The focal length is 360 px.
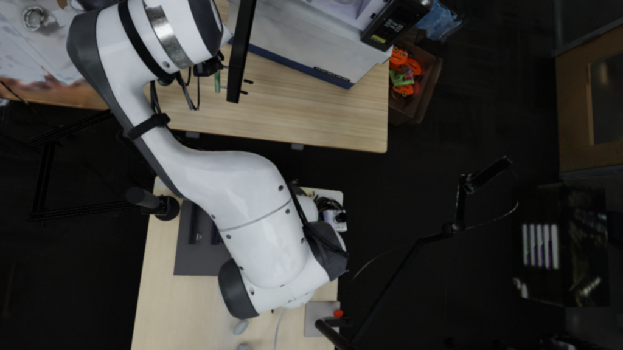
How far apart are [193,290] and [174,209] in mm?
277

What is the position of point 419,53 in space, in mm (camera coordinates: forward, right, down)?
(2280, 686, -771)

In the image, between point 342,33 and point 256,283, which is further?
point 342,33

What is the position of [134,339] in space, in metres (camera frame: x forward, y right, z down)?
(1.128, -0.556, 0.519)

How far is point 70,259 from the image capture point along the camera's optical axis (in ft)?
5.764

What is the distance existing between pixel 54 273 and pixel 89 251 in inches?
6.90

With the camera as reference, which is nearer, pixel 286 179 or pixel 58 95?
pixel 58 95

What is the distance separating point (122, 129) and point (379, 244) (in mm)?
1601

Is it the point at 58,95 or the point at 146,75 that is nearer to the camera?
the point at 146,75

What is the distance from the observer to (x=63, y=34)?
118.8cm

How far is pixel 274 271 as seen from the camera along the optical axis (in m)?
0.466

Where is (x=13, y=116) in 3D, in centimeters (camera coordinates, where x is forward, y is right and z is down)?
(176.5, -146.8, -28.9)

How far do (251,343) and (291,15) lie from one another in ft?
3.478

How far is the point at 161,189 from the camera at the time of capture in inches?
47.61

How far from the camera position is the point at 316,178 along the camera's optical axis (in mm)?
2153

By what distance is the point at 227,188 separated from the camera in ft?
1.456

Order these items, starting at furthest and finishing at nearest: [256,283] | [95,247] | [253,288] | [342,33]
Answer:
[95,247], [342,33], [253,288], [256,283]

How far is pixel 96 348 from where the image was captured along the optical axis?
1.740m

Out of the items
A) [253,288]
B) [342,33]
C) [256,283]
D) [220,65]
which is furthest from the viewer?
[342,33]

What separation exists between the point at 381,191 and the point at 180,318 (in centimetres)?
143.6

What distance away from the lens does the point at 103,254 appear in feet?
5.896

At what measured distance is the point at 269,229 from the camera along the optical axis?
45.3 cm

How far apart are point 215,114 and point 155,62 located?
2.711ft
